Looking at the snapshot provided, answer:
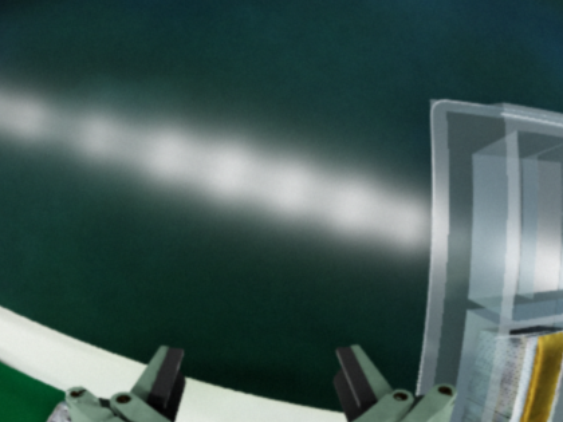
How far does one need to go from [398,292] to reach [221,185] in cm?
14.0

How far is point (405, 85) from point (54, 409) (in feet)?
1.18

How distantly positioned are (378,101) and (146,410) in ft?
0.75

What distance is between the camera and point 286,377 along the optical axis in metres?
0.25

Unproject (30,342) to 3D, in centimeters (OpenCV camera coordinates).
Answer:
(-18.4, 9.8, 23.4)

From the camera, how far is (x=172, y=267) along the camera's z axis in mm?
244

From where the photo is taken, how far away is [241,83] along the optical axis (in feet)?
0.81

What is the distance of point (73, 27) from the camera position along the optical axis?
23.7 centimetres

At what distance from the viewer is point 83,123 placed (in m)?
0.24

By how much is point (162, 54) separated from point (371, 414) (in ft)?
0.80

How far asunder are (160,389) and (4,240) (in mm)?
183

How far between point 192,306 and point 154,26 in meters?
0.20

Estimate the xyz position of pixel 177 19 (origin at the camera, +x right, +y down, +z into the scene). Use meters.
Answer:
(-0.071, -0.135, 0.243)

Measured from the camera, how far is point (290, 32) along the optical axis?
0.818 feet

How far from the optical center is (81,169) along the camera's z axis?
0.24 metres

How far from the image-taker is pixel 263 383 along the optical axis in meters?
0.25

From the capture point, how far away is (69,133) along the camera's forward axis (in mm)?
237

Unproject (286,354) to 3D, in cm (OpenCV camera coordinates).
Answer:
(0.4, 9.6, 25.0)
